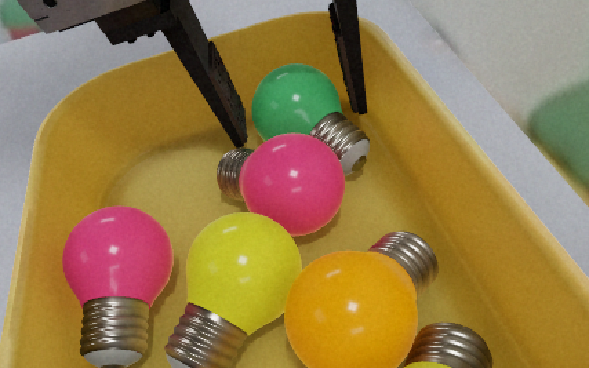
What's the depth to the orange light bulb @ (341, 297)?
Approximately 5.9 inches
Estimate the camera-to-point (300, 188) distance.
Approximately 7.6 inches
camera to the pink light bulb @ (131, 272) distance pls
Approximately 7.2 inches
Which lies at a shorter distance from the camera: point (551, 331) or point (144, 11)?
Point (551, 331)
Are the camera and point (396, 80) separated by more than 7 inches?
Yes
